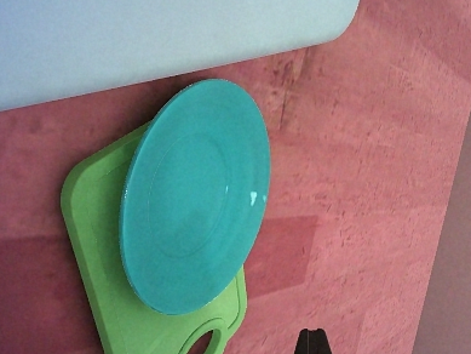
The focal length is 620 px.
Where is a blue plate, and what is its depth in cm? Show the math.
Pixel: (179, 244)
Edges: (165, 313), (223, 80)
Size in pixels = √((223 − 165)² + (313 − 80)²) = 240 px
Physical size ≈ 9.7 cm
Depth = focal length × physical size / size in pixels = 620 × 9.7 / 240 = 25.1 cm
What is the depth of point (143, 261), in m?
0.238
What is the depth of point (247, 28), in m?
0.104
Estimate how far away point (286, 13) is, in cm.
11.4
